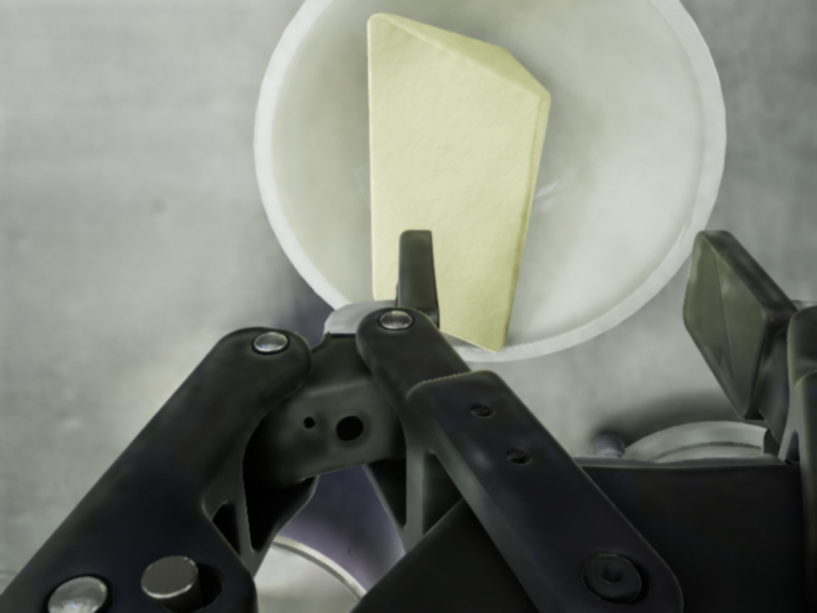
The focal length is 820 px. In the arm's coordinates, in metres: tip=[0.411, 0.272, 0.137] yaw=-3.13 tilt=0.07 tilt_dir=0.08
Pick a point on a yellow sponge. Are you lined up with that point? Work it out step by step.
Yellow sponge: pixel (426, 133)
Spot straight below the gripper: (538, 163)
Gap right in the image ≈ -0.030 m
Gap up in the image ≈ 0.016 m
Image right, in the arm's axes = (cos(yaw), sin(yaw)) = (cos(-3.13), sin(-3.13)) = (-1.000, -0.012)
Image up, in the arm's axes = (-sin(yaw), cos(yaw)) = (0.012, -1.000)
Move = gap right × image right + gap up × image up = -0.030 × (-1.000, -0.012) + 0.016 × (0.012, -1.000) = (0.030, -0.016) m
Target = tip + move = (0.411, 0.272) + (0.030, -0.016) = (0.441, 0.256) m
Distance to move = √(0.030² + (-0.016)²) = 0.034 m
Lined up (within 0.02 m)? 0.034 ≥ 0.02, so no
